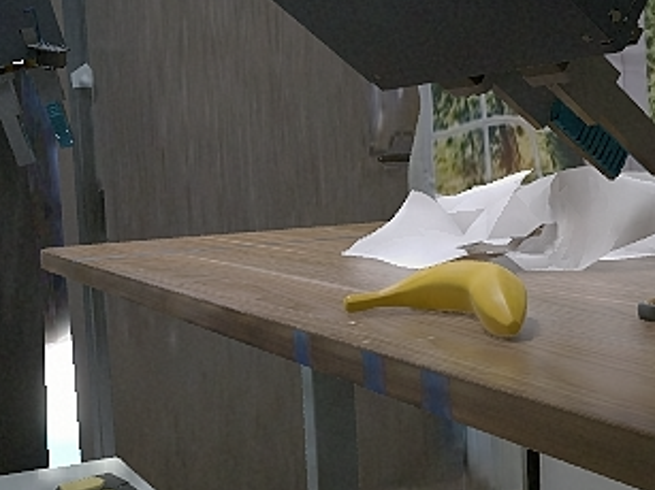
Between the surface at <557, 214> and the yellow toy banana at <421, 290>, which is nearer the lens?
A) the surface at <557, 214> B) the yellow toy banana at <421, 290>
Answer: B
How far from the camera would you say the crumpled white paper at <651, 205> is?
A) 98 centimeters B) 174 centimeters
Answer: A
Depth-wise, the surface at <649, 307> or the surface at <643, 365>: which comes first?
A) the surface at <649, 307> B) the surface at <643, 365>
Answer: B
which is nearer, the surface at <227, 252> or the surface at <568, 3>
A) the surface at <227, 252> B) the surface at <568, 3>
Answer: B
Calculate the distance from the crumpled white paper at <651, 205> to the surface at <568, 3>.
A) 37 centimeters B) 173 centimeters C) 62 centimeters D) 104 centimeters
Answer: C
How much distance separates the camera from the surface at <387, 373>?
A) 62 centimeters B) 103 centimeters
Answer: A
